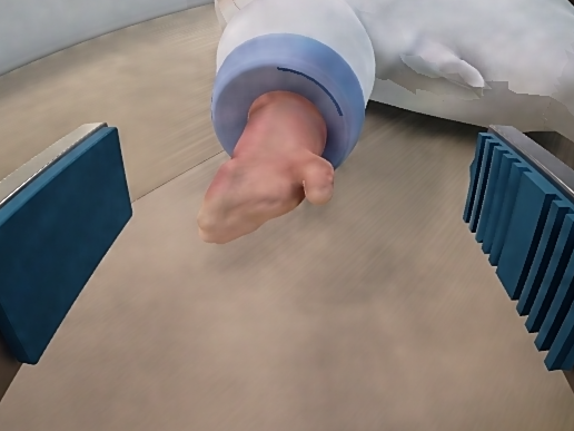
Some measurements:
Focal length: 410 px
whats the distance to point (455, 228) from the gripper fingers
Measure in cm. Number only.

12.3

State whether point (256, 64) appears left or right of the gripper.

left

up or down in the picture so the gripper points at point (256, 64)

up

